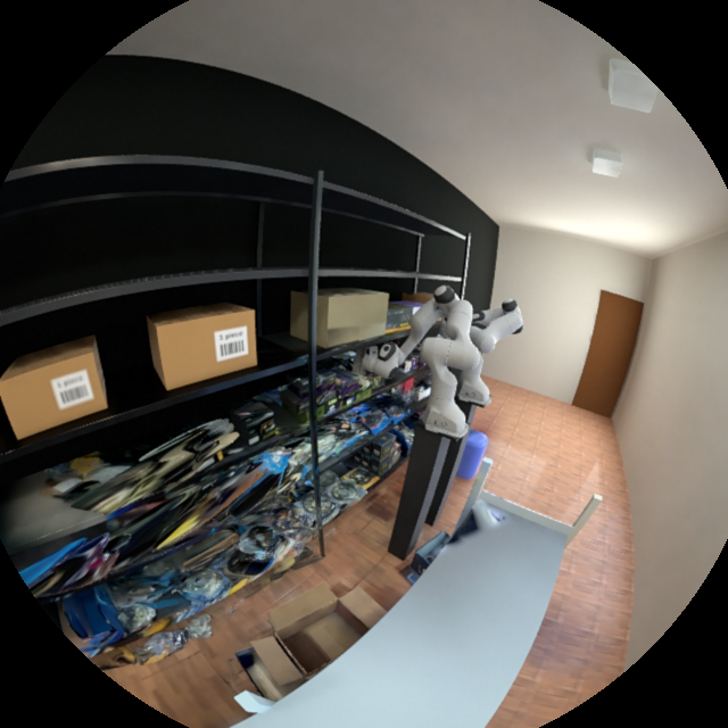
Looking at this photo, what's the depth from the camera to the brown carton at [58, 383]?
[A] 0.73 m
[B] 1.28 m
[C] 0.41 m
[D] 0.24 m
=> C
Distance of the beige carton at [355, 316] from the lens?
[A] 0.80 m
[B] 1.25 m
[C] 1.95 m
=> B
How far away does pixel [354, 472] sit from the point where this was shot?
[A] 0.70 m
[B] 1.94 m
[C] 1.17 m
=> B
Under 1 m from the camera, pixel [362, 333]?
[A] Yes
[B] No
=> B
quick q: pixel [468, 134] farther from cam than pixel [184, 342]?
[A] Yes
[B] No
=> A
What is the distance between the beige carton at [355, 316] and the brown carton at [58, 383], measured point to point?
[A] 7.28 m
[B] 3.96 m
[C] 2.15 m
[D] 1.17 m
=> D
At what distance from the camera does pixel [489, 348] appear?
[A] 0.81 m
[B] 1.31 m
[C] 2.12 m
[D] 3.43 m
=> B
